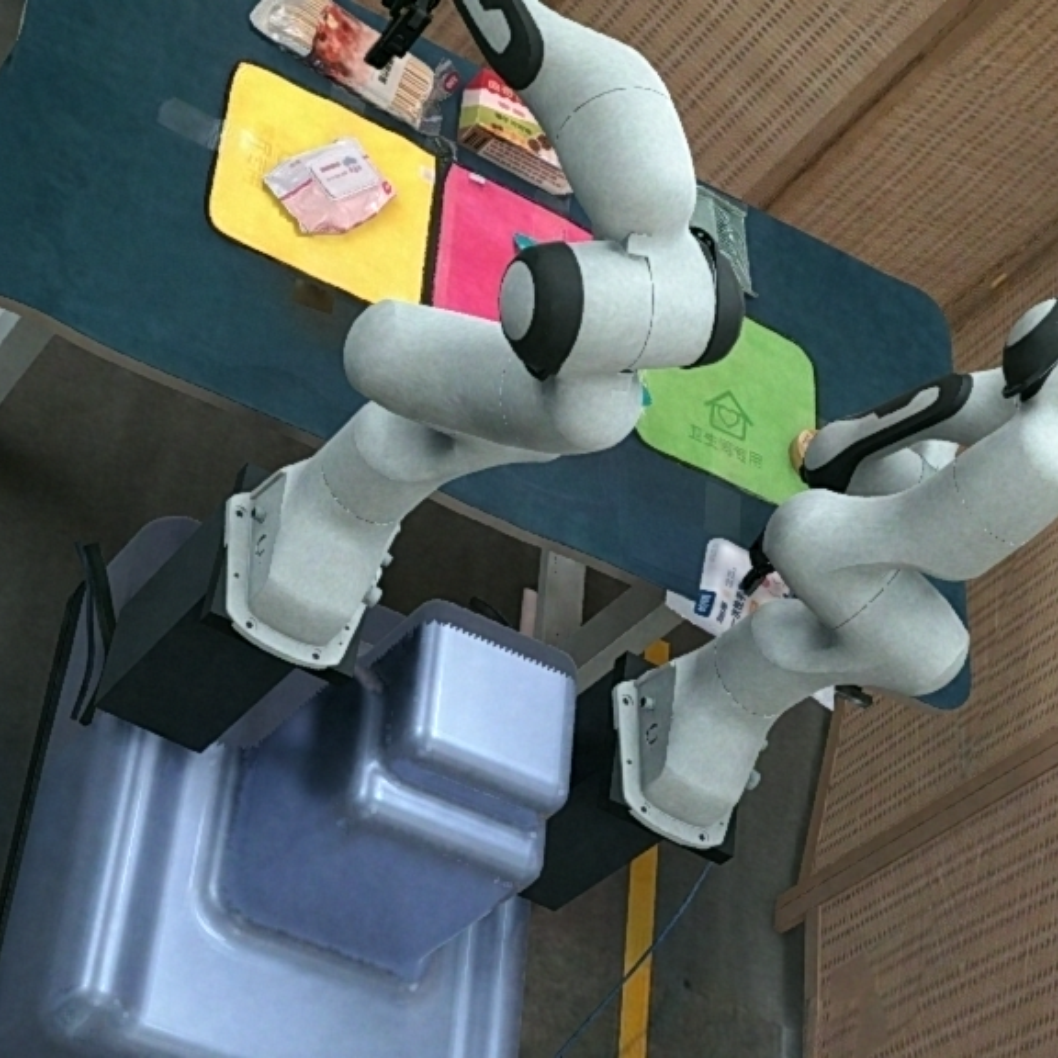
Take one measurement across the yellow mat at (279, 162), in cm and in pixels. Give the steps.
True size ≈ 36.5 cm
Endpoints: (156, 106), (427, 229)
Size in pixels = √((427 - 156)² + (229 - 106)²) = 298 px
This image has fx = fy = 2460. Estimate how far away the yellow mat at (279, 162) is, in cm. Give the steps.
Depth = focal length · true size / size in pixels = 2460 · 36.5 / 298 = 301.3 cm
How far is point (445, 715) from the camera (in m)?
2.621
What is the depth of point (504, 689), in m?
2.686
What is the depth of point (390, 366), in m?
2.328
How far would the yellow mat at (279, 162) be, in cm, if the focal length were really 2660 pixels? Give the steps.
Depth = focal length · true size / size in pixels = 2660 · 36.5 / 298 = 325.8 cm
